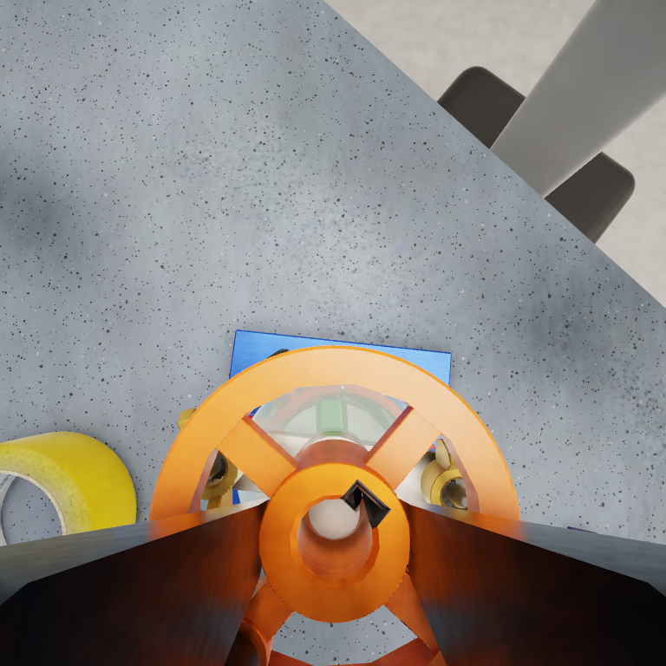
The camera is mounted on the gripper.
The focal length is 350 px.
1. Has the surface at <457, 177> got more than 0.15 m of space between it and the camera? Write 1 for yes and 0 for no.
1
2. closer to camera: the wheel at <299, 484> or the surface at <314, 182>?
wheel at <299, 484>
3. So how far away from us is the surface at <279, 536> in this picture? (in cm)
9
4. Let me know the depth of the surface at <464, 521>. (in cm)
6
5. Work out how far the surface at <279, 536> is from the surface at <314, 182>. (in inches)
9
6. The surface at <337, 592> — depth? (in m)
0.08
